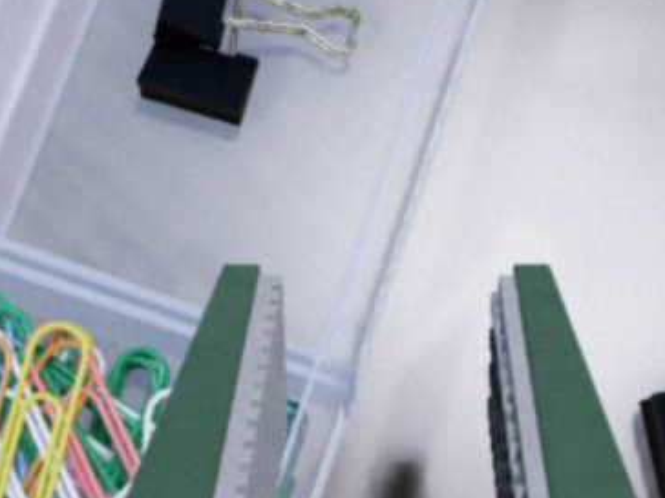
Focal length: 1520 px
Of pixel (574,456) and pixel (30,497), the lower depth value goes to pixel (574,456).
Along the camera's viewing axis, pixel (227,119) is 11.0 inches out.
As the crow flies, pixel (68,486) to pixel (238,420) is 3.5 inches.
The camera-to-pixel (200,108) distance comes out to 11.0 inches.
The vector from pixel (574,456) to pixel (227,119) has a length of 5.6 inches.
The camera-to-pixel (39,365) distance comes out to 9.8 inches.
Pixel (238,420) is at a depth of 6.4 inches.
